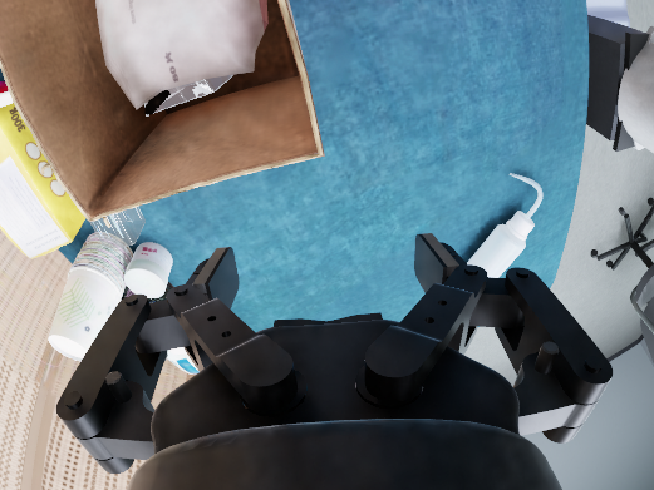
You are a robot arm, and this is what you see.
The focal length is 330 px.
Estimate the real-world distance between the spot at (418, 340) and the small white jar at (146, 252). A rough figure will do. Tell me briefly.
Somewhere around 36cm.

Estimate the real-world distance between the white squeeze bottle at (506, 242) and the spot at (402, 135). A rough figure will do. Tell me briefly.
Somewhere around 19cm.

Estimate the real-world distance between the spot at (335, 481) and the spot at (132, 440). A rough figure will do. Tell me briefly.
Somewhere around 6cm.

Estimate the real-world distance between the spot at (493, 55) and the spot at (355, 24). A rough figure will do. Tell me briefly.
Somewhere around 14cm.

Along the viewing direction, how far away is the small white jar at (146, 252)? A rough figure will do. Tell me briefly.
About 34cm.

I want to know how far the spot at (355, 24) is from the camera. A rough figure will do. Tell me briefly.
Somewhere near 22cm.

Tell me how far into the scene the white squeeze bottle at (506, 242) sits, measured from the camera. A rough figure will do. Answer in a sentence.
The white squeeze bottle at (506, 242) sits about 36cm away.

